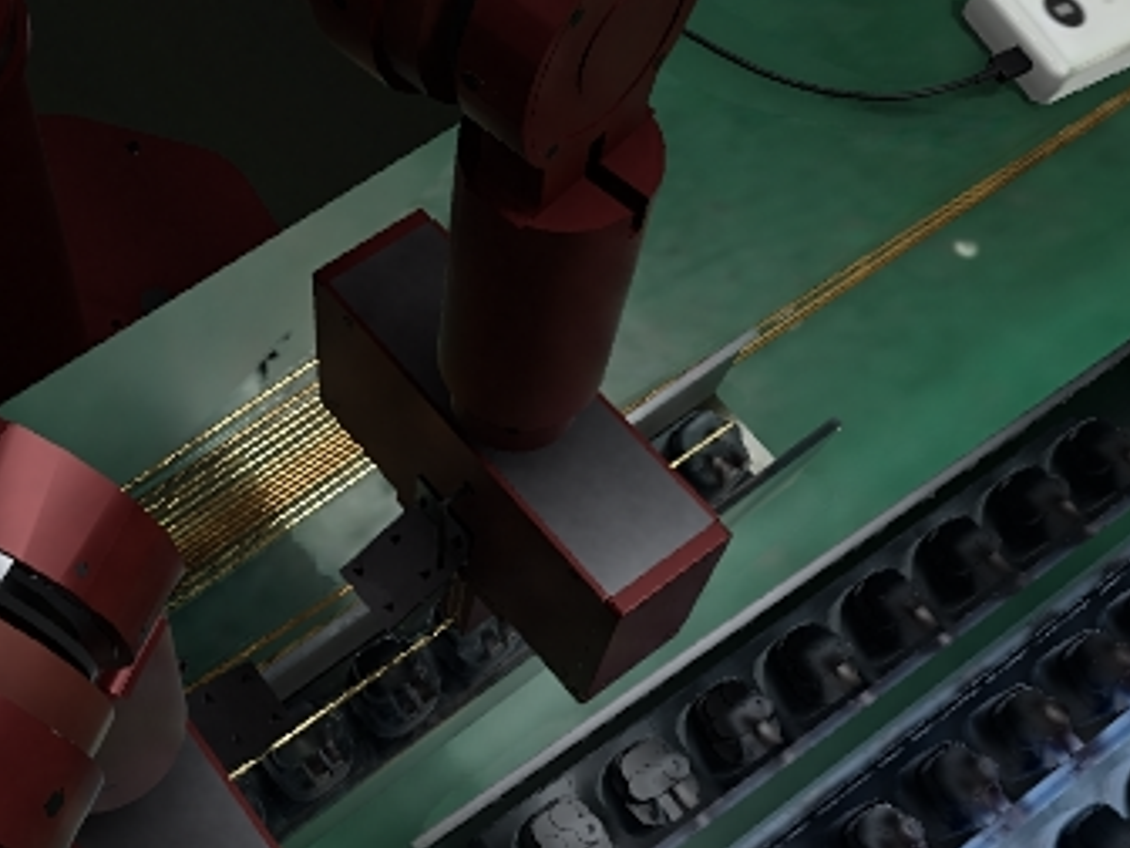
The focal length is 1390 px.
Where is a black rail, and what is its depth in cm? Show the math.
Pixel: (939, 540)
Opposite edges: (1035, 407), (1115, 520)
Apparent span = √((1115 − 1035)² + (520 − 407)²) = 138 px
Actual span ≈ 5.8 cm
Distance = focal length × actual span ÷ apparent span = 1390 × 5.8 ÷ 138 = 58.4 cm
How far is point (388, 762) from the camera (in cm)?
52.4
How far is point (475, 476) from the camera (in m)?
0.403
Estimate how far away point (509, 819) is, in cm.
54.8
